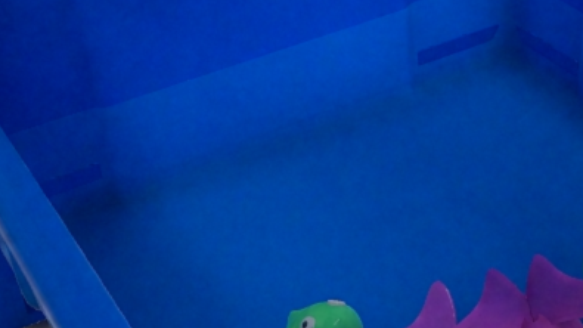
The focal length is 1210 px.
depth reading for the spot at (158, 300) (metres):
0.302
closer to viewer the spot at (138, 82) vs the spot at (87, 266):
spot at (87, 266)
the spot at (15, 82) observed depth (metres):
0.312
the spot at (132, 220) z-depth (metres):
0.331
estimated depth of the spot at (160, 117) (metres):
0.333
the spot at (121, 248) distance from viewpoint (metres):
0.321
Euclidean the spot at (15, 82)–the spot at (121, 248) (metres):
0.051
